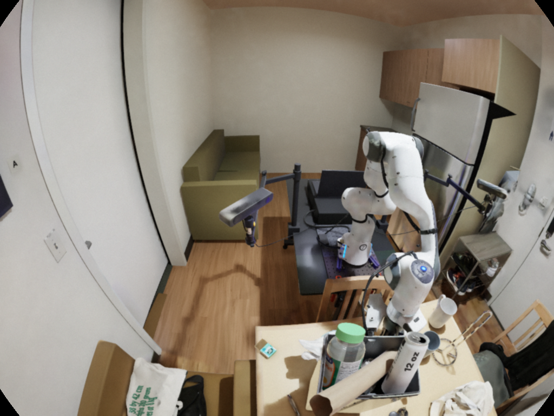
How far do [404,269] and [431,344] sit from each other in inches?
19.23

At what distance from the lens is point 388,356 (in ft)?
1.287

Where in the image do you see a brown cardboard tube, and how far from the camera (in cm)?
[348, 387], 28.3 cm

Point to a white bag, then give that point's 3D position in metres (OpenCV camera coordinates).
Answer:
(160,386), at (-0.492, 0.753, 0.665)

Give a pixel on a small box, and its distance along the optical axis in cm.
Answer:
(270, 350), 70.1 cm

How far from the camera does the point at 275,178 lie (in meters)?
1.119

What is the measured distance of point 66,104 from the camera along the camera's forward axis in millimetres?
706

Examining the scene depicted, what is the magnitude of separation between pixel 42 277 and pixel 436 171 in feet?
7.888

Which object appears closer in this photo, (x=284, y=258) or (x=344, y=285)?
(x=344, y=285)

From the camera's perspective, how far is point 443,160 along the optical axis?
1.405m

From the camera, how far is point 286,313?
65.54 inches

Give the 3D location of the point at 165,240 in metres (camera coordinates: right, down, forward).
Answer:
(-1.004, 0.294, 1.867)

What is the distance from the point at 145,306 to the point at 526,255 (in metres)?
3.276

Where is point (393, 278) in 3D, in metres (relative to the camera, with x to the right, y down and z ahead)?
(0.310, 0.188, 0.532)

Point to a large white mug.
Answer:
(445,313)

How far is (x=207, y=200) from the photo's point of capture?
6.698 ft

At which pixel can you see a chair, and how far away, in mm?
(335, 285), 873 mm

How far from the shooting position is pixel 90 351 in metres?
0.622

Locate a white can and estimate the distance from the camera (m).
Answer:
(400, 368), 0.328 m

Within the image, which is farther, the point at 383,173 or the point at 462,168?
the point at 462,168

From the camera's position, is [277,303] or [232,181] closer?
[277,303]

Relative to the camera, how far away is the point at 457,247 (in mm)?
1596

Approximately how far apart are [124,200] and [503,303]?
3366 mm
